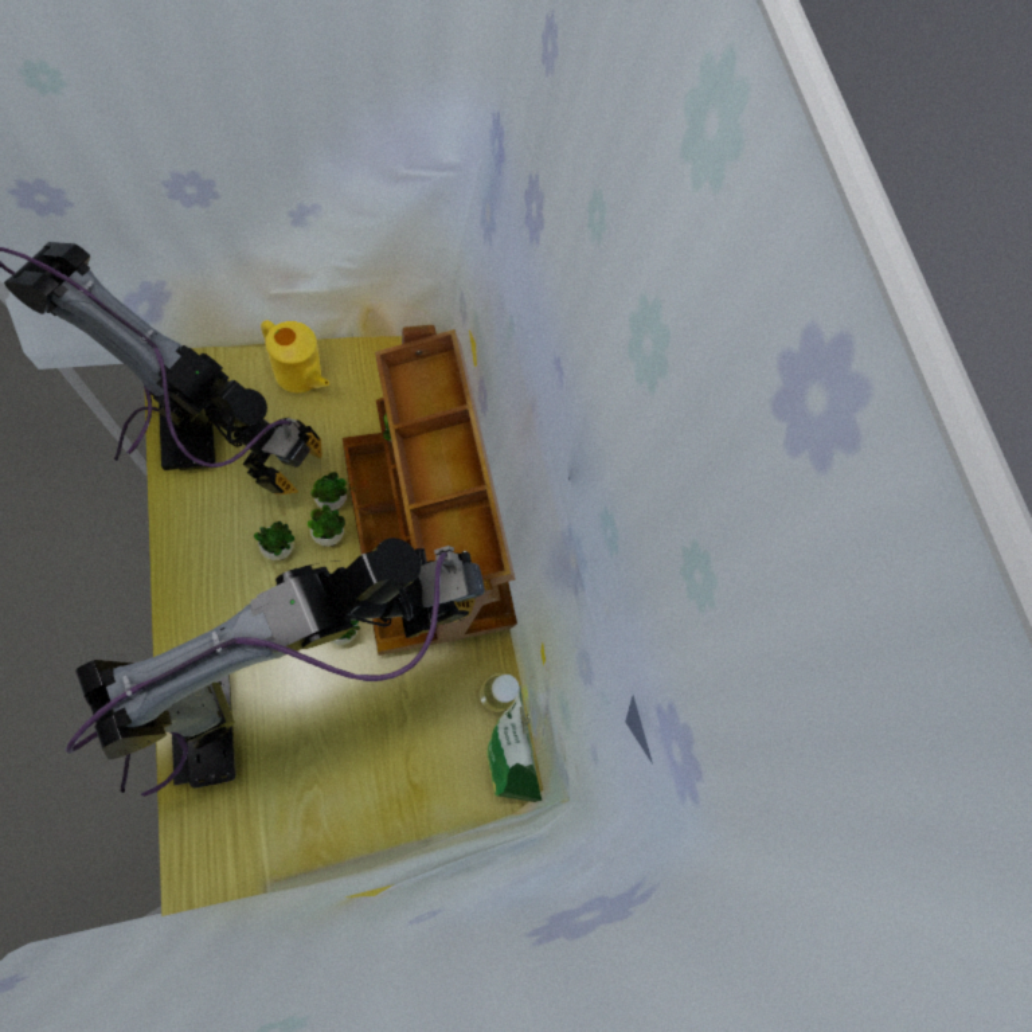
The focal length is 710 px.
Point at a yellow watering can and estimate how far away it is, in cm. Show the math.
Pixel: (284, 351)
Endpoints: (285, 321), (304, 392)
Size in the image = sqrt((304 - 285)^2 + (392 - 321)^2) = 73 px
Physical size: about 14.2 cm
Distance from the camera = focal length * physical size / size in the image = 710 * 14.2 / 73 = 138.1 cm
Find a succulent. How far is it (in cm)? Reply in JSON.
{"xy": [276, 540], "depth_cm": 125.6}
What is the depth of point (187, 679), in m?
0.759
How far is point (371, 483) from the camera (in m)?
1.381
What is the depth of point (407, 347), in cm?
107.1
